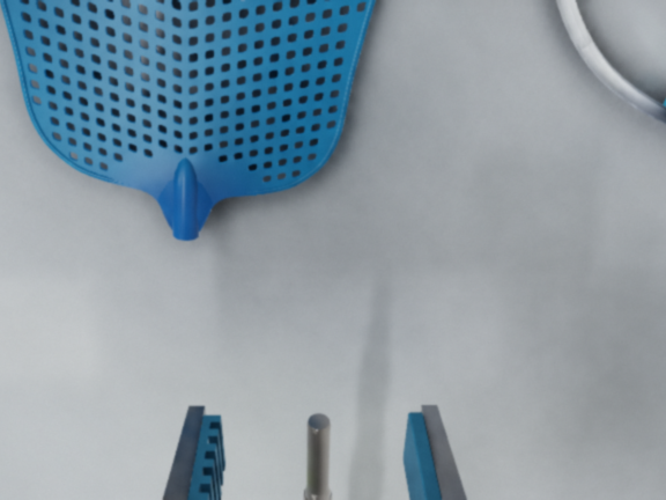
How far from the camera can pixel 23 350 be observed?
0.220m

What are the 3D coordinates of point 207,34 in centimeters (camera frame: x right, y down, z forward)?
(-3.4, -5.9, 16.8)

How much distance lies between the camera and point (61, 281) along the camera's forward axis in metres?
0.206

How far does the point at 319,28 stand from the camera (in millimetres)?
165

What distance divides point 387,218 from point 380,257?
1.5 centimetres

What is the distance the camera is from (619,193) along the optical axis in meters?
0.197

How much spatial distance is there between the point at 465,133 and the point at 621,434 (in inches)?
5.79

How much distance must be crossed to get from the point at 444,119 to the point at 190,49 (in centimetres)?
7.5

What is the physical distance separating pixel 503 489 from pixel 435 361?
0.078 metres

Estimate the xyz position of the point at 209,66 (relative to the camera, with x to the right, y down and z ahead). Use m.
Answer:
(-0.034, -0.050, 0.168)

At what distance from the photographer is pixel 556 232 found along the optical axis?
203mm

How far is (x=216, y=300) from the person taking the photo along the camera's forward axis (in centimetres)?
21.2

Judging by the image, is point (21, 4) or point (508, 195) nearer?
point (21, 4)

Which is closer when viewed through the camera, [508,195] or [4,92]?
[4,92]

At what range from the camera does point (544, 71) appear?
17.7 centimetres

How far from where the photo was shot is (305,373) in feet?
0.753

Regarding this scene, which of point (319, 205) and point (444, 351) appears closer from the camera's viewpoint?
point (319, 205)
